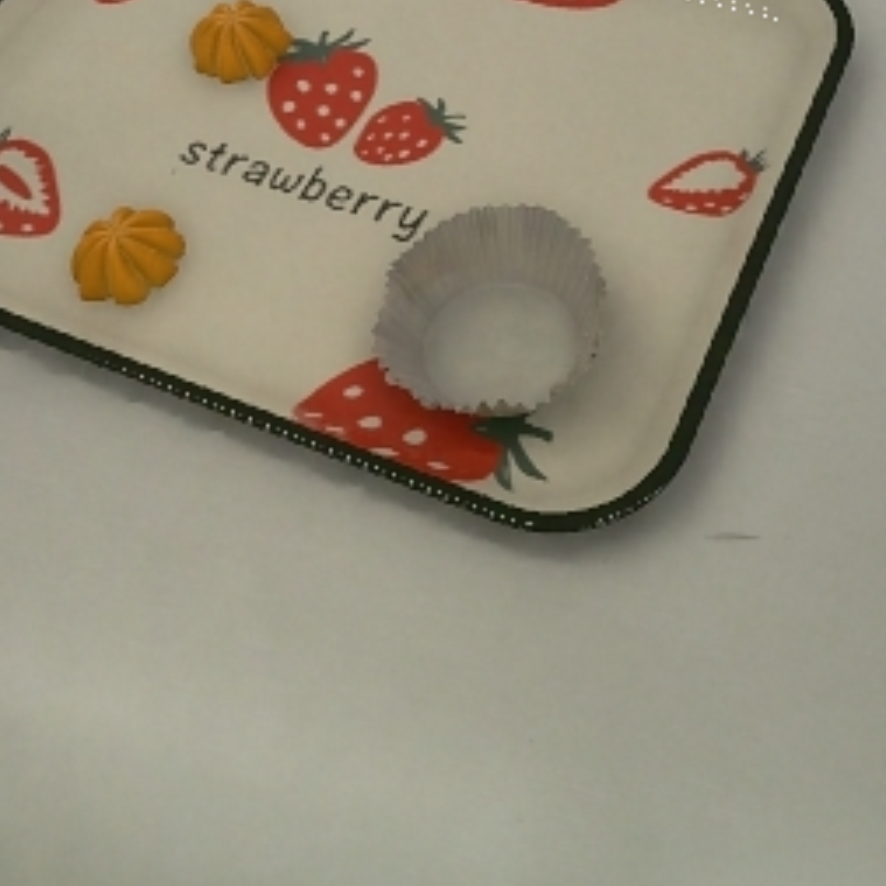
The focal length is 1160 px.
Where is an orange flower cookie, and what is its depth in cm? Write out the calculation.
Location: (110, 267)
Edge pixels: (73, 255), (184, 255)
Size in pixels = 184 - 73 = 111 px
Actual size: about 4.1 cm
Distance from the camera = focal length * actual size / size in pixels = 1160 * 4.1 / 111 = 42.8 cm
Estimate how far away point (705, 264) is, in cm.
41.4
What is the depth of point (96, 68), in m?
0.51
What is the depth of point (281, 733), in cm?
34.9
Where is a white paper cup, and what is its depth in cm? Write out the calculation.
Location: (425, 313)
Edge pixels: (389, 291), (601, 326)
Size in pixels = sqrt((601 - 389)^2 + (326 - 291)^2) = 215 px
Actual size: about 7.3 cm
Distance from the camera = focal length * actual size / size in pixels = 1160 * 7.3 / 215 = 39.4 cm
